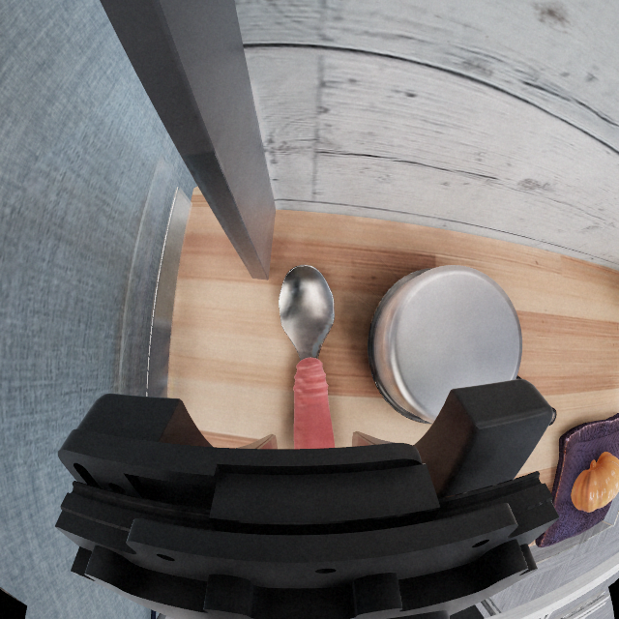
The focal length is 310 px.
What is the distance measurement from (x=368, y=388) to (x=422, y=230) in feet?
0.347

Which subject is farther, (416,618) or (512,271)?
(512,271)

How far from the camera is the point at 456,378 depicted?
14.7 centimetres

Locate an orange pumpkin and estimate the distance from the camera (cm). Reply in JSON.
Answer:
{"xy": [600, 488], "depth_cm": 13.2}

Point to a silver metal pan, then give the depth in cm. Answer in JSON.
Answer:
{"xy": [465, 317], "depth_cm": 15.1}

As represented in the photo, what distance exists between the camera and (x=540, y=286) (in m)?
0.183

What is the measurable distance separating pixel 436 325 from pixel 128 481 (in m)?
0.148

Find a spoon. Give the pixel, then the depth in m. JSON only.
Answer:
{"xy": [299, 307], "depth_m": 0.177}

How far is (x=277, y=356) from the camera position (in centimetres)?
17.6

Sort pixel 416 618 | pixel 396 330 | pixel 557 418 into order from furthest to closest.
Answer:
pixel 557 418
pixel 396 330
pixel 416 618

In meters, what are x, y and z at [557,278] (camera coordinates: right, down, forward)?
(0.194, -0.025, 0.185)

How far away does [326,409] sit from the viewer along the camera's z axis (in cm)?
15.8

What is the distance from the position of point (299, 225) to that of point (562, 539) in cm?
34.0

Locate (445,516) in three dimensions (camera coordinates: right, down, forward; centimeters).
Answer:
(1.9, 2.9, 3.4)

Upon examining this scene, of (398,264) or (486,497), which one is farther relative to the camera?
(398,264)

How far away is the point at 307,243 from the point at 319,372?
7.8cm

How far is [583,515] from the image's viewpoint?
14.5 cm

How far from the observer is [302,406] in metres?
0.158

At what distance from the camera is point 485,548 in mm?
29

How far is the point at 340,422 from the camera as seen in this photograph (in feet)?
0.562
